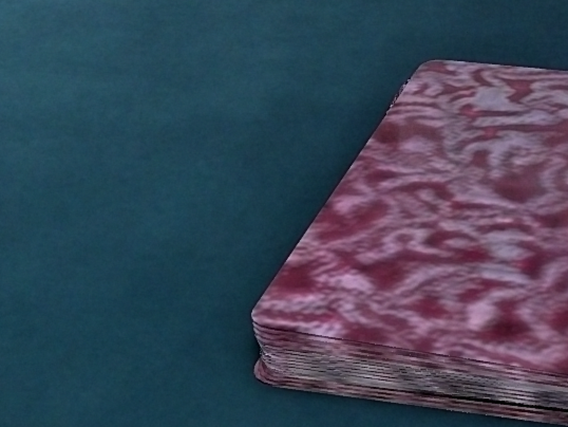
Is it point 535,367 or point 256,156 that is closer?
point 535,367

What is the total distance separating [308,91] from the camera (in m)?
0.285

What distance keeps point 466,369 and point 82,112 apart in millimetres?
108

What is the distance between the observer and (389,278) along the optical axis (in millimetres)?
217

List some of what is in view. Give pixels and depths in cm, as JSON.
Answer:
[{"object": "pink marbled block", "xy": [466, 295], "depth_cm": 21.2}]

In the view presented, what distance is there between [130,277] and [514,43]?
100 mm

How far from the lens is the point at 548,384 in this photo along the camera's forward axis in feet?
0.643

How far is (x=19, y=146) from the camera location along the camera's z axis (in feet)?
0.893

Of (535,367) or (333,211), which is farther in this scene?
(333,211)

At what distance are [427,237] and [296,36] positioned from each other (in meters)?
0.091

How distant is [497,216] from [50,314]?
0.064 metres

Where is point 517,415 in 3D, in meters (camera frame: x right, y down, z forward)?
(0.028, 0.025, 0.198)

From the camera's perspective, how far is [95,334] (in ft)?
0.721

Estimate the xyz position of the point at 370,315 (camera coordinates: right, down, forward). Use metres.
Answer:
(0.011, 0.013, 0.209)

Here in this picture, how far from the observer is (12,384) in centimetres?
21.0

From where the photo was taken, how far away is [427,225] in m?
0.229

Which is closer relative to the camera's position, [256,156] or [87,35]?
[256,156]

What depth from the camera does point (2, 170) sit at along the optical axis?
0.868ft
